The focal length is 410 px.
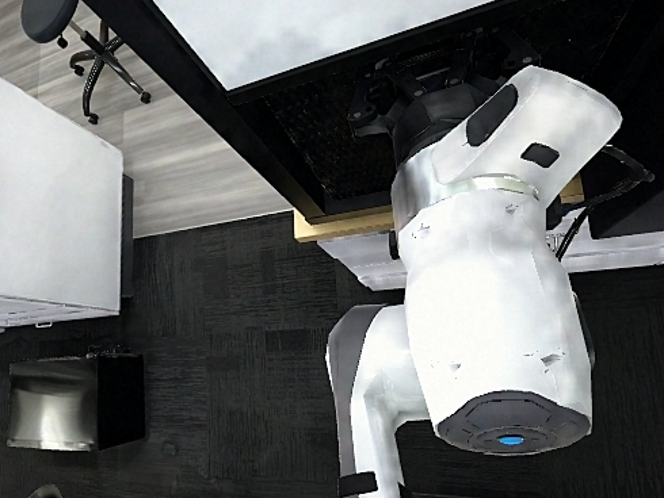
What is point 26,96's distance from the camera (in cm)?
145.5

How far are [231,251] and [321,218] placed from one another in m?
1.12

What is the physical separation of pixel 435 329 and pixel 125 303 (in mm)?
1940

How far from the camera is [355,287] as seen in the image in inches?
62.23

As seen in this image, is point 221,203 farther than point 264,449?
Yes

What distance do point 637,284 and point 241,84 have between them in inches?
56.23

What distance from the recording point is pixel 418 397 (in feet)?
0.98

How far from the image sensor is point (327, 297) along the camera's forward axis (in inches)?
62.90

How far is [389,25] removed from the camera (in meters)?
0.34

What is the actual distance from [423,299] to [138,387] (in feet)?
5.90

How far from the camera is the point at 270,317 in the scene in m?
1.63

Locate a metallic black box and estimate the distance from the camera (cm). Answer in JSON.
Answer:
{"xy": [81, 417], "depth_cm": 142.0}

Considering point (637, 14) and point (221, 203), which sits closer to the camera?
point (637, 14)

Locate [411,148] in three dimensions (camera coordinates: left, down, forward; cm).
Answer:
(-5.1, -6.7, 30.5)

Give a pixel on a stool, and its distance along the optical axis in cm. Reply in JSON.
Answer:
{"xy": [46, 25], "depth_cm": 169.2}

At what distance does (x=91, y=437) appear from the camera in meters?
1.39

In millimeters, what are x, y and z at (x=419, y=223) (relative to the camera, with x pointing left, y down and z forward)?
(-51, -13, 264)

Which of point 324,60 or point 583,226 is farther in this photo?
point 583,226

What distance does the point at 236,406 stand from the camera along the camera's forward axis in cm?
157.2
